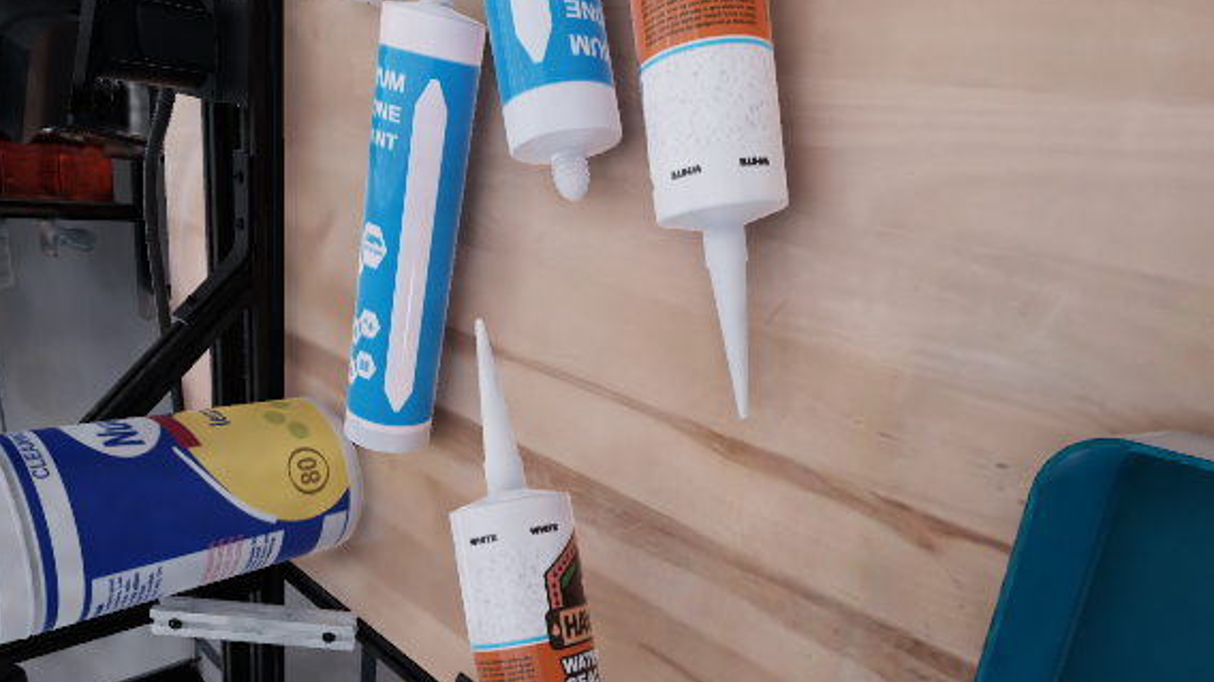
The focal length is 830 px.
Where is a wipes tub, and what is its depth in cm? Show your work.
Position in the image: (227, 516)
Opposite edges: (161, 415), (205, 583)
Span in the image = sqrt((205 - 161)**2 + (583 - 415)**2) = 174 px
Real span ~ 10.3 cm
Distance from the camera = focal length * real span / span in the image = 830 * 10.3 / 174 = 49.1 cm
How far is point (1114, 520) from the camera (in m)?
0.257
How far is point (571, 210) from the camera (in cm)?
38.6
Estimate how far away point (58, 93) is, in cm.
44.6
